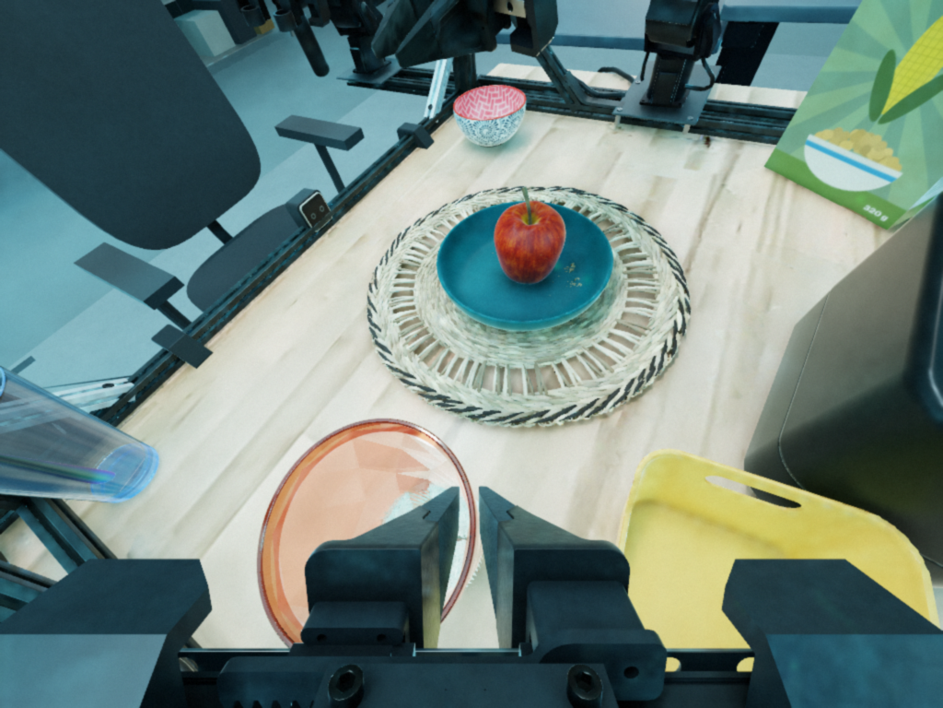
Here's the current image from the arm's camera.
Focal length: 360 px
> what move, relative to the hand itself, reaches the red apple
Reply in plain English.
Looks like 2.5 inches to the right, 5.5 inches up and 8.6 inches forward.
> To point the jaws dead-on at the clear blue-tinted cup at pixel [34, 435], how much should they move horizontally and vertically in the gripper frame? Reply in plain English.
In the end effector's frame, pointing the fingers straight at the clear blue-tinted cup at pixel [34, 435] calls for a shift of 12.2 inches to the left and 0.6 inches down.
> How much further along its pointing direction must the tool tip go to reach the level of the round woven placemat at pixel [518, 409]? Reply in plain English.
Approx. 7.0 inches.
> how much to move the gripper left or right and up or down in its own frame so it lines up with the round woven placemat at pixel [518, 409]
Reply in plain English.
To line the gripper up with the round woven placemat at pixel [518, 409] in its own frame, it should move 1.8 inches to the right and 1.0 inches down.
